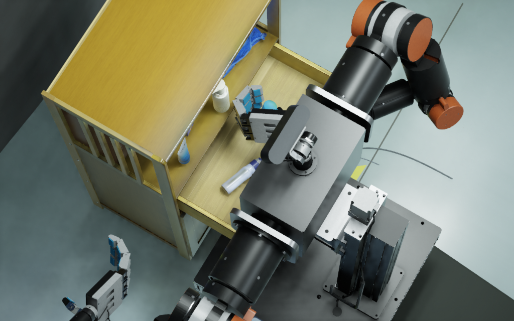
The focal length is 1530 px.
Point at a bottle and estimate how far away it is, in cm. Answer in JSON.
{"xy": [241, 178], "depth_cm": 436.9}
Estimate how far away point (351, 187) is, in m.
3.999
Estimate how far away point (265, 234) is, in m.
3.710
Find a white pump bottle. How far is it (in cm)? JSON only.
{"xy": [220, 107], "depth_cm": 427.8}
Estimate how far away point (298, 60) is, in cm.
440.0
